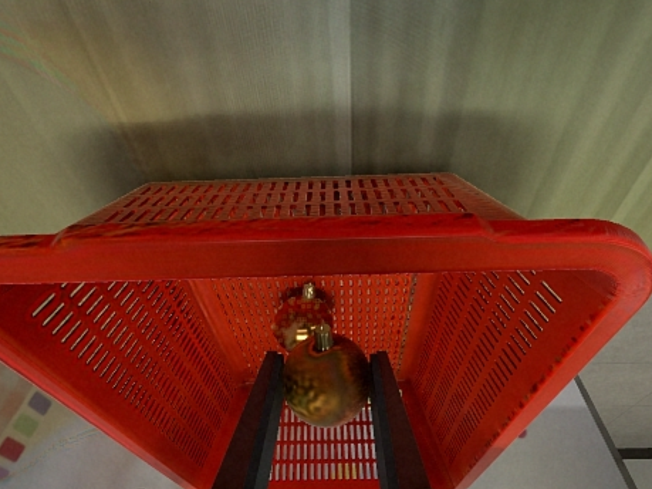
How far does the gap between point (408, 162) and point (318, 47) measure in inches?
3.19

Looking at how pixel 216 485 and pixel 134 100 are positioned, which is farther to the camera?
pixel 134 100

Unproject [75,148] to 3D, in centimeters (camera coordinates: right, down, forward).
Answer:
(-14.6, -5.6, 21.2)

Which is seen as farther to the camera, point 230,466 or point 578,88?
point 578,88

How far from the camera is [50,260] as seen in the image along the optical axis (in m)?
0.117

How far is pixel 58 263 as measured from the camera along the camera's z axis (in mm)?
118

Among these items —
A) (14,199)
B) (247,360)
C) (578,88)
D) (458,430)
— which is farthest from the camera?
(247,360)

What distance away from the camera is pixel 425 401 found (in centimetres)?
35.8

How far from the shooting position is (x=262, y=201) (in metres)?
0.182

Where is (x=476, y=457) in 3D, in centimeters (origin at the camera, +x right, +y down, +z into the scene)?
(11.8, 16.6, 26.5)

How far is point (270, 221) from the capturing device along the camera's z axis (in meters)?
0.113

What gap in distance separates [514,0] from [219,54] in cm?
13.8

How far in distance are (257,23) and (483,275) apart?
18.0cm

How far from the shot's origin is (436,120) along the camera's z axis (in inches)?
7.65

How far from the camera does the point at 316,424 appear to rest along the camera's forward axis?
0.445 feet

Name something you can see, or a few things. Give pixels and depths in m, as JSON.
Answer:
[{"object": "gold ball ornament", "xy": [323, 363], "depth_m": 0.134}, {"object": "red plastic basket", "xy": [479, 377], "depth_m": 0.236}]

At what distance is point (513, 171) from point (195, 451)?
1.148 ft

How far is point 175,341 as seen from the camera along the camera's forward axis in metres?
0.274
